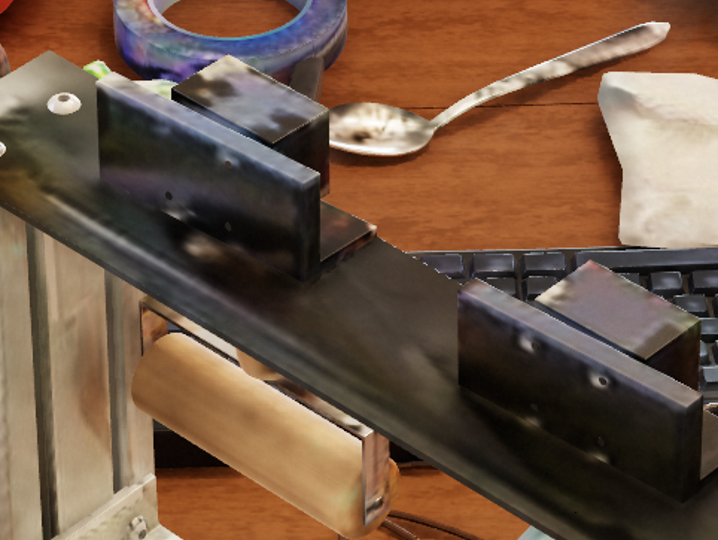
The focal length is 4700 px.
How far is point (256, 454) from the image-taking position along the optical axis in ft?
5.977

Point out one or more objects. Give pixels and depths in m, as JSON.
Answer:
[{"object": "aluminium frame stand", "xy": [688, 510], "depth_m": 1.629}]

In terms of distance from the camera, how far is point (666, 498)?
1.634 metres

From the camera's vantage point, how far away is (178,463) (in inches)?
80.58

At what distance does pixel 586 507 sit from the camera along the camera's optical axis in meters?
1.630

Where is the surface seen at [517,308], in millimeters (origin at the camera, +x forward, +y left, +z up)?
(1646, -56, -13)

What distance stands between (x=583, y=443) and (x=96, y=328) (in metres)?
0.282

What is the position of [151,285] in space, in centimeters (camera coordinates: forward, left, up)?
(173.0, 7.7, -0.6)

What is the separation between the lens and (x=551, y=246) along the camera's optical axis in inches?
85.59

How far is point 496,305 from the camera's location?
5.405 feet

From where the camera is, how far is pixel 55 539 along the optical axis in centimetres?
190.2

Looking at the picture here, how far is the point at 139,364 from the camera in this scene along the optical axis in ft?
6.091

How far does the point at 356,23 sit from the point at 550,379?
69.3 centimetres
